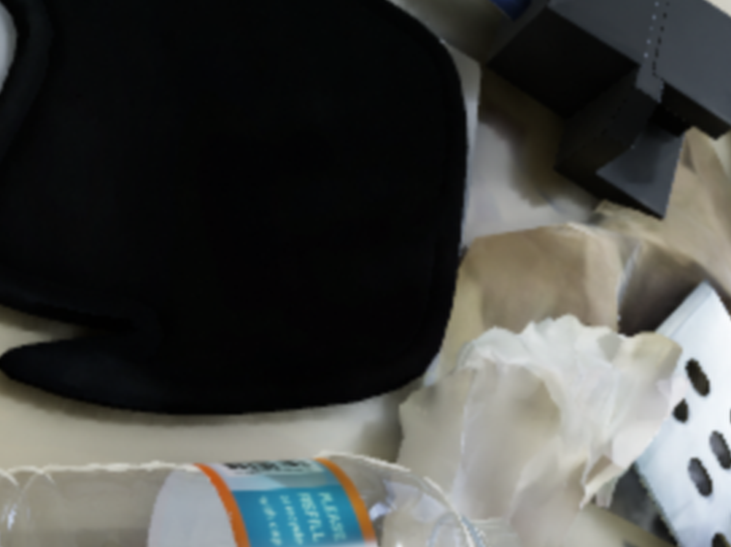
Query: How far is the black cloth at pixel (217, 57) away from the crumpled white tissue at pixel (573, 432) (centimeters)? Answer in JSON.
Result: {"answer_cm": 16.4}
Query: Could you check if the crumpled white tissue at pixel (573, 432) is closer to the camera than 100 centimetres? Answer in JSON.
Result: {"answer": true}
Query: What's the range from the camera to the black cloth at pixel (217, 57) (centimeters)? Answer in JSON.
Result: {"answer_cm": 46.4}
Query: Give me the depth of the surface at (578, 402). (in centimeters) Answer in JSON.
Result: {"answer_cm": 44.0}
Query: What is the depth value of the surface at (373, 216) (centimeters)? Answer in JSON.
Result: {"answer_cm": 47.4}
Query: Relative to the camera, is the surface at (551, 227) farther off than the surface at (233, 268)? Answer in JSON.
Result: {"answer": true}
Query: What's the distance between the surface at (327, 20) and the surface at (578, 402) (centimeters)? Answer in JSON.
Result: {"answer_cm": 16.0}
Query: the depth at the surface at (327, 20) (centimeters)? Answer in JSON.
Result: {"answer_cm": 49.7}
